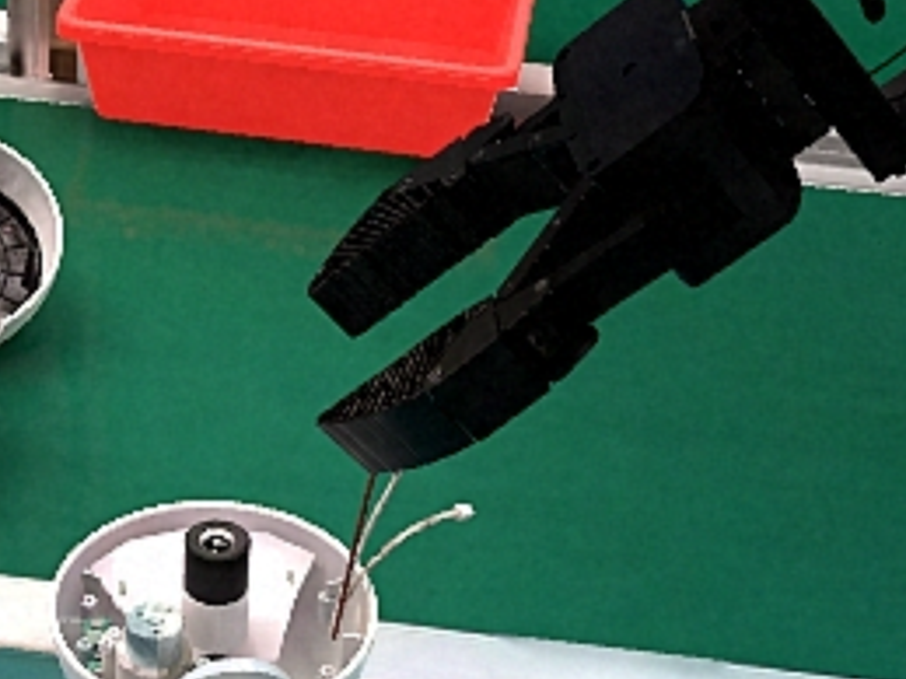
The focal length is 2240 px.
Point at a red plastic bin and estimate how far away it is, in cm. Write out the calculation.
Position in the image: (397, 33)
Opposite edges: (66, 0), (524, 54)
Span in pixels = √((524 − 66)² + (54 − 0)²) = 461 px
Actual span ≈ 25.1 cm
Distance = focal length × actual span ÷ span in pixels = 2240 × 25.1 ÷ 461 = 122.0 cm
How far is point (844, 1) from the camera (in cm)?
143.5
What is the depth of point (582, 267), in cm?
66.5
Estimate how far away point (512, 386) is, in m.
0.677
